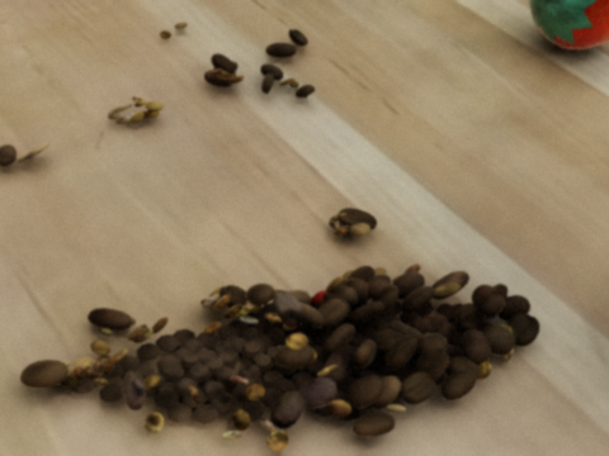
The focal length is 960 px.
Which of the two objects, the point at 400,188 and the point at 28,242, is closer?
the point at 28,242

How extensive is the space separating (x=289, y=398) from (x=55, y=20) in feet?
0.73

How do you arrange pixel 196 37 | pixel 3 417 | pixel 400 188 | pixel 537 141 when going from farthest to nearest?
pixel 196 37, pixel 537 141, pixel 400 188, pixel 3 417

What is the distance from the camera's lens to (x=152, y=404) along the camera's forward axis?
23.7cm

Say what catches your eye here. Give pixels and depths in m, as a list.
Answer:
- spilt beans (399,335): 0.247 m

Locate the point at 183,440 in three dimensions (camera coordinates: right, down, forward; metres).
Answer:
(-0.029, 0.051, 0.230)

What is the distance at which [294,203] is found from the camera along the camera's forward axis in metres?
0.31

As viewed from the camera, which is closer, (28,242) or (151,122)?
(28,242)

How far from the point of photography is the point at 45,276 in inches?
10.62

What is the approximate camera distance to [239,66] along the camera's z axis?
37.0 cm

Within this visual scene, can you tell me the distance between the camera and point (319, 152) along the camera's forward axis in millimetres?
329

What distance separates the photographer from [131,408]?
228 mm

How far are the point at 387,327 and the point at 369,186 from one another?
7.0 cm

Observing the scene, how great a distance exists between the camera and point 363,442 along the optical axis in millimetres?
233

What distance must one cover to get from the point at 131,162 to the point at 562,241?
14.2cm

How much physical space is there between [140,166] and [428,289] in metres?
0.11

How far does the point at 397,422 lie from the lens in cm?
23.9

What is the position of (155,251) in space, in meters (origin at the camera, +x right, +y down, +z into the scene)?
(-0.044, 0.007, 0.282)
